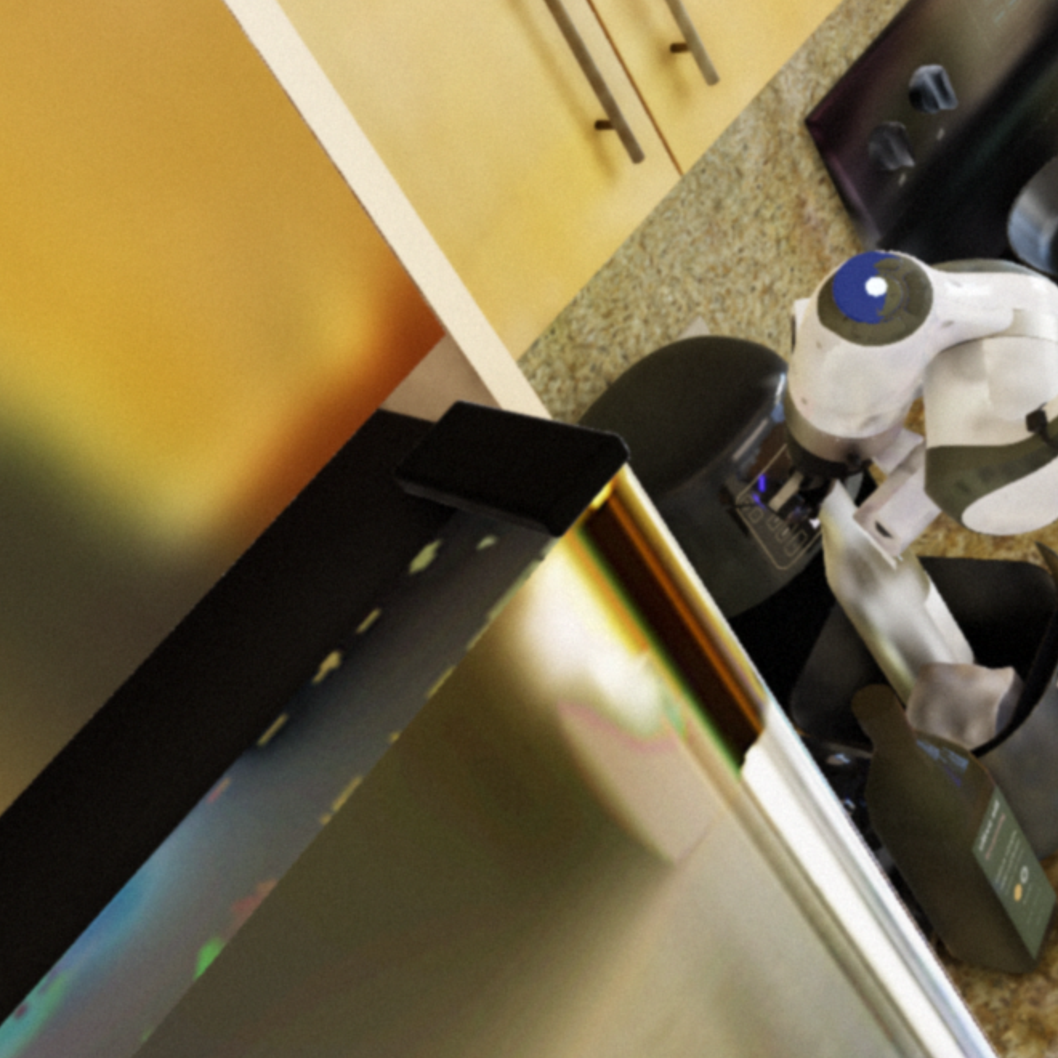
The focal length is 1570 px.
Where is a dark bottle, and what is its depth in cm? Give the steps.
Position in the image: (951, 869)
Endpoints: (907, 883), (1014, 817)
Size in the image = √((1014 - 907)² + (883 - 817)²) = 126 px
Actual size ≈ 9.6 cm
Depth = focal length × actual size / size in the image = 1570 × 9.6 / 126 = 119.6 cm
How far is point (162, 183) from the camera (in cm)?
58.6
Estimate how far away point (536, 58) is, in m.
1.137
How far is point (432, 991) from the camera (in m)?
0.606
